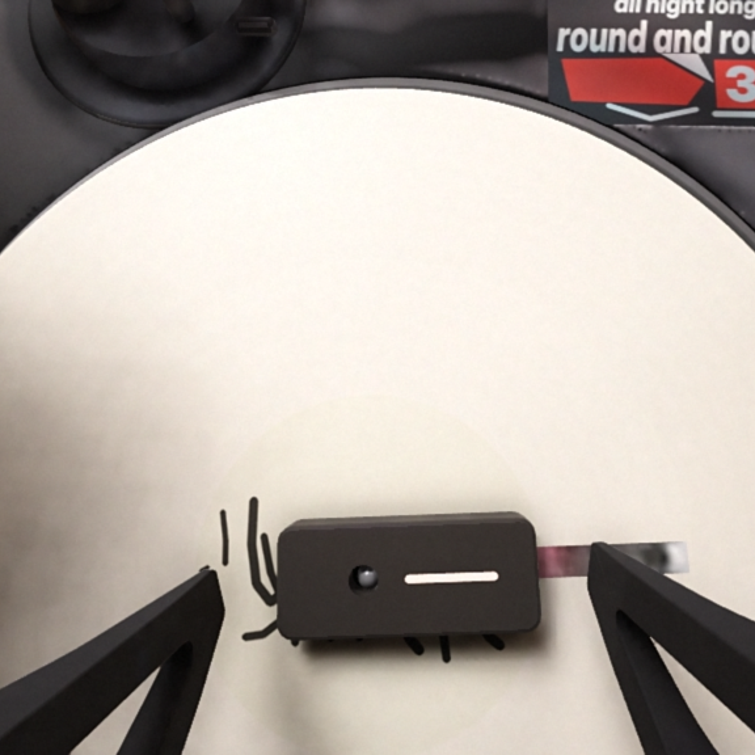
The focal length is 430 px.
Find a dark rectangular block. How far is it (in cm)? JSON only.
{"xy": [429, 581], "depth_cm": 11.2}
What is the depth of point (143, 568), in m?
0.124
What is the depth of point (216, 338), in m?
0.132
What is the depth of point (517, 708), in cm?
11.8
